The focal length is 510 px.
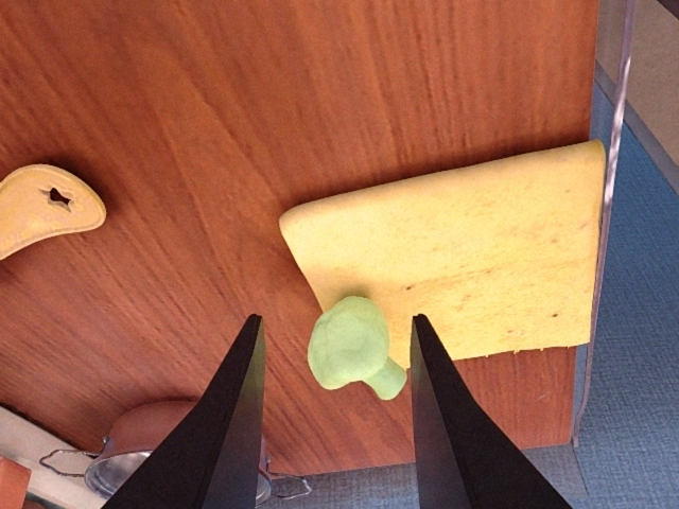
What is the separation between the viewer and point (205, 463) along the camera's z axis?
0.08 meters

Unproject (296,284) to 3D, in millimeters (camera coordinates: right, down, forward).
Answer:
(-17, 12, 204)

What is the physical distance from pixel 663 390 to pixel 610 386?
0.04m

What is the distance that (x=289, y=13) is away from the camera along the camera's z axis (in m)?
0.13

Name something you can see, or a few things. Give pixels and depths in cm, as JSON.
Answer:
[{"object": "green broccoli", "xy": [363, 340], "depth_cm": 17.1}]

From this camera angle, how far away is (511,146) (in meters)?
0.16

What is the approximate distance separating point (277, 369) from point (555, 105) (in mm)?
171

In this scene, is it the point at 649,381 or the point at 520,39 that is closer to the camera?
the point at 520,39

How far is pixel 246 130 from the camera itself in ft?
0.50

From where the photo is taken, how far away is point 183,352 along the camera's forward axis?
23.9 centimetres

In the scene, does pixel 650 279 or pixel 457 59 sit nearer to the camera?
pixel 457 59

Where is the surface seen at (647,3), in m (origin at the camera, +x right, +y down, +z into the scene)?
(0.493, -0.401, 0.818)

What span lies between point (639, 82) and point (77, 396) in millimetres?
1010

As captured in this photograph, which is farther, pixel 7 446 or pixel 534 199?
pixel 7 446

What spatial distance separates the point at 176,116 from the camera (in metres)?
0.15

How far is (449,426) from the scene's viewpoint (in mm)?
85

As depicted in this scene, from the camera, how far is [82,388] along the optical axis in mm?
263

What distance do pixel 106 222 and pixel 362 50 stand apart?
0.11 meters
